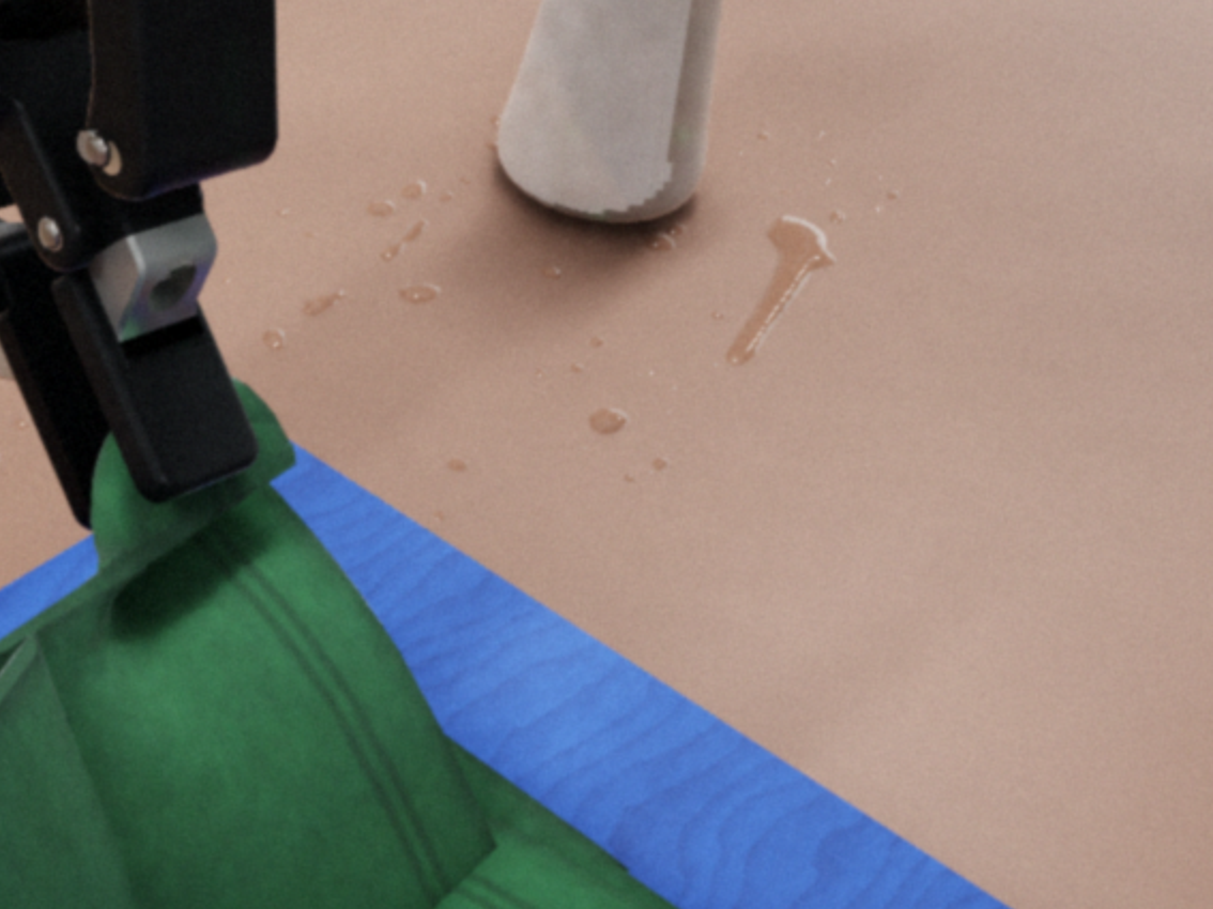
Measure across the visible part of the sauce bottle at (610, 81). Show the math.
Real size ≈ 6.4 cm
Opposite edges: (518, 72), (712, 93)
Apparent size = √((712 − 518)² + (93 − 72)²) = 195 px
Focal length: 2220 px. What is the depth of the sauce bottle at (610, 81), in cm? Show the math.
Depth = focal length × real size / apparent size = 2220 × 6.4 / 195 = 72.9 cm
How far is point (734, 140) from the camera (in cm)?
79.0
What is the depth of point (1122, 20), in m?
0.89
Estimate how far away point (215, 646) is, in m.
0.35
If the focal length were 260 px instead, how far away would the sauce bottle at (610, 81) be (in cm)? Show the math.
Depth = focal length × real size / apparent size = 260 × 6.4 / 195 = 8.5 cm
